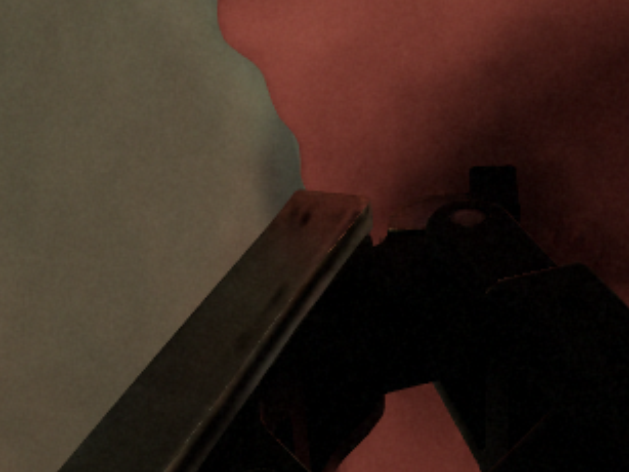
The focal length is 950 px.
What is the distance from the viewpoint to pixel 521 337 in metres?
0.097

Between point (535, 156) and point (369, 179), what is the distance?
1.04 inches

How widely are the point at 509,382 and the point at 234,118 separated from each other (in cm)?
21.3

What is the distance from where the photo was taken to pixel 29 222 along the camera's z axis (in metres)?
0.232

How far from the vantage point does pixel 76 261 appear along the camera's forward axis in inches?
9.66

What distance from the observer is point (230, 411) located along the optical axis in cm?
9.4

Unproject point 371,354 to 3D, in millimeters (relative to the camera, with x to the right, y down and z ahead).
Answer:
(8, 15, 126)

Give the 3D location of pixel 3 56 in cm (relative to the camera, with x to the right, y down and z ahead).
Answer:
(-6.9, -4.1, 22.3)

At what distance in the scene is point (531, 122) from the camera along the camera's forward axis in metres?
0.140

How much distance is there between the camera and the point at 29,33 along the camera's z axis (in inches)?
9.03

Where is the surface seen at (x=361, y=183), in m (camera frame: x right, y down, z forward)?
(0.008, -0.008, 0.152)

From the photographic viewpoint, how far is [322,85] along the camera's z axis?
146mm

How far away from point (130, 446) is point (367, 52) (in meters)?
0.073

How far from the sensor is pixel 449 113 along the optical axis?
140mm

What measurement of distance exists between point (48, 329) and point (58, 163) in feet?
0.129

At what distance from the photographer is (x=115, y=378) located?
0.259 metres

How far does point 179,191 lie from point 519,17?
0.544 feet
